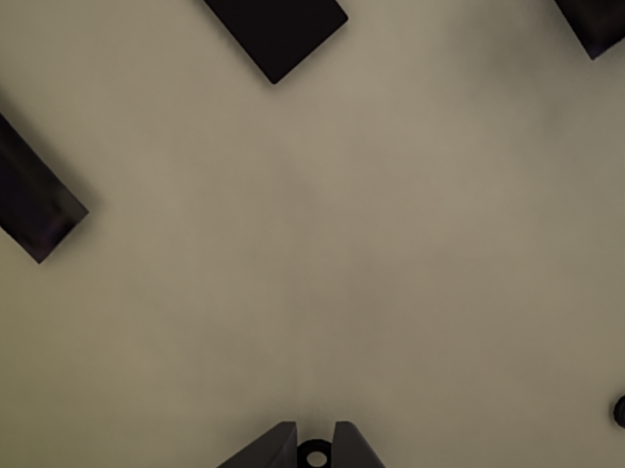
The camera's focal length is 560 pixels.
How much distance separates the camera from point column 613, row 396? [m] From the lens, point column 613, row 396 is about 0.099 m away.
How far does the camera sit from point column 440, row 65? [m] Looking through the camera, point column 440, row 65 is about 0.086 m away.
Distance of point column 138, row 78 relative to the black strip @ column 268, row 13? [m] The Euclidean distance from the black strip @ column 268, row 13 to point column 138, row 78 measures 0.023 m.
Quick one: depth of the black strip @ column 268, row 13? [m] The range from the camera to the black strip @ column 268, row 13 is 0.084 m.
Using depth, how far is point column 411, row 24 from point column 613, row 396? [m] In the real scene, point column 411, row 24 and point column 613, row 396 are separated by 0.075 m, point to point.
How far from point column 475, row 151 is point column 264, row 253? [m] A straight line from point column 264, row 253 to point column 475, row 151 would be 0.039 m long.
